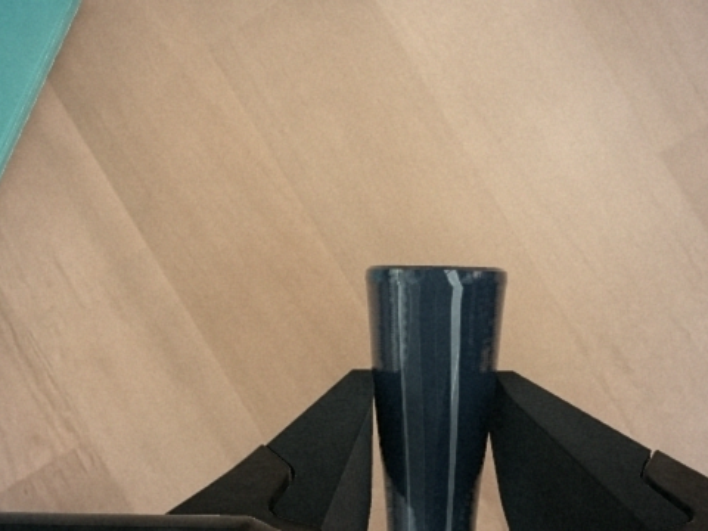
* **more distant: the surface at 326,375 or the dark blue shaker at 432,379:** The surface at 326,375.
* **distance between the surface at 660,323 and the dark blue shaker at 432,379:** 12.0 cm.
* **the surface at 660,323 depth estimate:** 18.7 cm.
* **camera-to-surface at 331,30 distance:** 19.1 cm.
* **distance from camera to the surface at 437,33:** 18.8 cm.
* **depth at the surface at 462,475:** 9.6 cm.
* **viewer distance to the surface at 233,506:** 6.0 cm.
* **depth reading for the surface at 269,503:** 6.1 cm.
